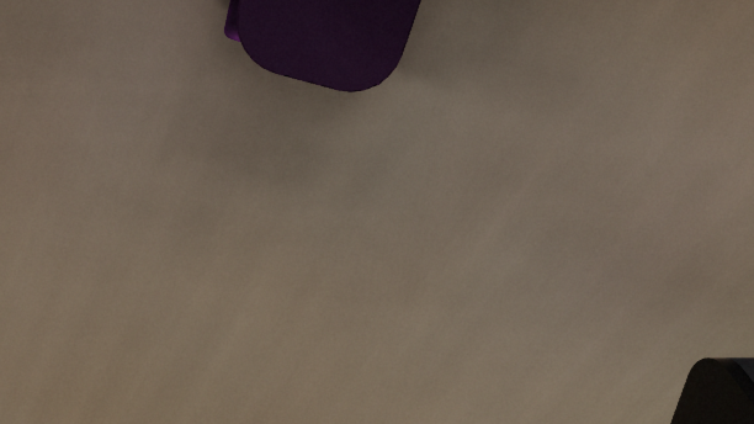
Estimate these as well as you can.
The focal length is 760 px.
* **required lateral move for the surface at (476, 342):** Right
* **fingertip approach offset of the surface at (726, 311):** 9 cm
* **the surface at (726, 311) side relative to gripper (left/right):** Right
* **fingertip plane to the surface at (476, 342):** 10 cm
